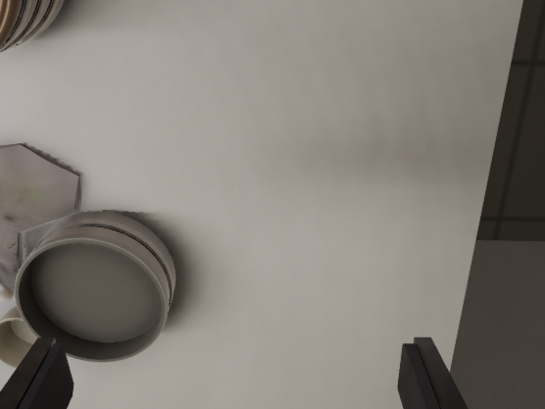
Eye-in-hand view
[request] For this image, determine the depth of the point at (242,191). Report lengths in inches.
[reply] 10.1 inches
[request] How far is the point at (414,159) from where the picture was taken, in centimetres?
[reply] 24.9 centimetres
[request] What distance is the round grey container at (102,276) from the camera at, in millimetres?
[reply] 259 millimetres
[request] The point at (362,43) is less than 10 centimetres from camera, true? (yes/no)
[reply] no
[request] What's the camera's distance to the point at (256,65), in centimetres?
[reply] 23.2 centimetres
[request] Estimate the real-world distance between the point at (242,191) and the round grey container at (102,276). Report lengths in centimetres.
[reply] 7.6 centimetres
